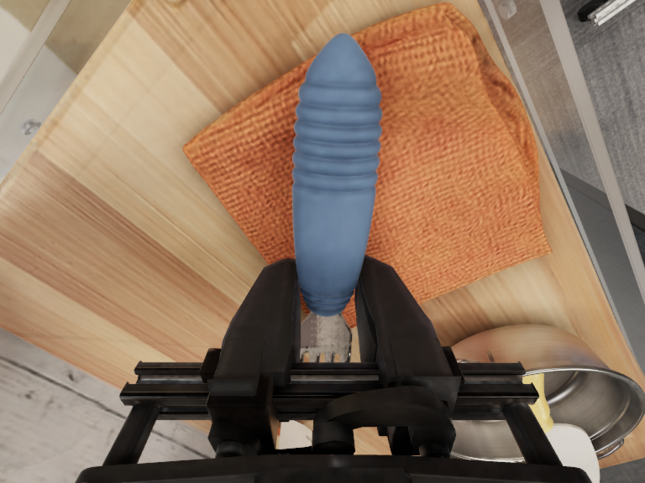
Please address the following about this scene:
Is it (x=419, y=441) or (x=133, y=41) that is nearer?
(x=419, y=441)

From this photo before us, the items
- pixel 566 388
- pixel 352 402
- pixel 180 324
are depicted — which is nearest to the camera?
pixel 352 402

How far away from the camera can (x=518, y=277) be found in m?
0.14

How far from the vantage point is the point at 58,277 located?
14.1cm

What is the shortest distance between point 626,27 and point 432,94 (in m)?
0.81

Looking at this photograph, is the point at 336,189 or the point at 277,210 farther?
the point at 277,210

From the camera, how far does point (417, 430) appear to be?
0.07 meters

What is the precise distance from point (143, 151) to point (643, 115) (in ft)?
3.14

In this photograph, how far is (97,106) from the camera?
0.333 feet

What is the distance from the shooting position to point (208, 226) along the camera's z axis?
0.13 meters

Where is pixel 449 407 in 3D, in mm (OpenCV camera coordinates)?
(28, 37, 70)

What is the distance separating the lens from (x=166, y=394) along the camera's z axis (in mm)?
73

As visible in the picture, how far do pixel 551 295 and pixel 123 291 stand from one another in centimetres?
19.8

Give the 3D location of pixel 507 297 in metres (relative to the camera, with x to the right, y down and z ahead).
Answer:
(0.086, 0.026, 0.145)

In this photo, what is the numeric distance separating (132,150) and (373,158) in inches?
3.35

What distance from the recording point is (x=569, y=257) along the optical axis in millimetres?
133

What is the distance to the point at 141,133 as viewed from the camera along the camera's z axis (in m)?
0.11
